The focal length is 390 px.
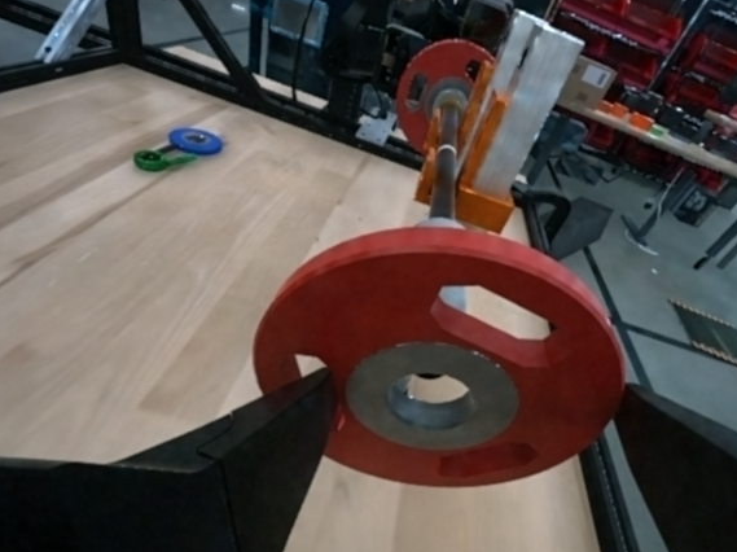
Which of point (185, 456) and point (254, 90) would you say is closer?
point (185, 456)

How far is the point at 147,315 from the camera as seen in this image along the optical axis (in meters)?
0.339

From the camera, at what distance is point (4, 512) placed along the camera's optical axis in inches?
1.64

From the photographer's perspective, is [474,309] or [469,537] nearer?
[469,537]

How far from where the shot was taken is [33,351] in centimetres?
29.5

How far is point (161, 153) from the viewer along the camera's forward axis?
51.6 cm

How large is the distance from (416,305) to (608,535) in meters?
0.304

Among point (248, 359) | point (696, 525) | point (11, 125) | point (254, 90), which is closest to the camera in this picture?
point (696, 525)

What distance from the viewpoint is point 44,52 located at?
615 millimetres

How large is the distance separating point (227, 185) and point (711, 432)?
532 mm

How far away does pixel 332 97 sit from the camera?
2.265ft

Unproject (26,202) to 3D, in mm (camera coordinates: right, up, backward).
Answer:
(-313, 65, -411)

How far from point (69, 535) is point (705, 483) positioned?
3.65 inches

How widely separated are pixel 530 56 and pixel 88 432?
323mm

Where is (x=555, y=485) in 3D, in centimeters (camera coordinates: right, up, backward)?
(15.5, -17.3, -29.3)

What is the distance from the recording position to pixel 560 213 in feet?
2.316

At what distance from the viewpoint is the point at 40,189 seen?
430 mm
